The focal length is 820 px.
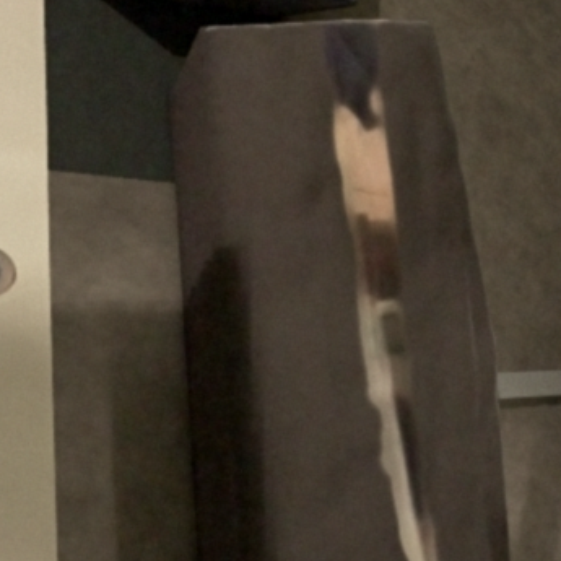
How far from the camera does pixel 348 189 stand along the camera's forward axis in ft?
4.30

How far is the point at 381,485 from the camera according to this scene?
119.1cm

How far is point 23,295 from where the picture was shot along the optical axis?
0.42m

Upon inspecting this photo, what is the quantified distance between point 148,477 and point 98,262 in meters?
0.34

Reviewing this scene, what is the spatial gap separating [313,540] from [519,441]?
0.77 meters

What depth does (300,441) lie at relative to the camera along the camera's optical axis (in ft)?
3.77

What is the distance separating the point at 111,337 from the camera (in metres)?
1.28

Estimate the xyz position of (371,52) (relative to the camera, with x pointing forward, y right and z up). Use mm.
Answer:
(1410, 153, 390)

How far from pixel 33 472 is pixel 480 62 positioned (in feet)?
6.04

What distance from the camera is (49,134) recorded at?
1.29 metres

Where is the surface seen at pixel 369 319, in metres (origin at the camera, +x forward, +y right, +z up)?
(1.256, 0.130, -0.057)

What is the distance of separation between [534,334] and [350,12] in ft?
2.67

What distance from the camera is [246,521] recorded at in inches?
45.02

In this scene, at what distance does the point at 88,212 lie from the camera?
1304 mm

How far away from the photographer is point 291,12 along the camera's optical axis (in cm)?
159.0

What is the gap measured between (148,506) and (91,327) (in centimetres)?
28.2

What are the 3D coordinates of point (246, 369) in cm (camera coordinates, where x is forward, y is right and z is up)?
(118.3, -5.1, -12.6)
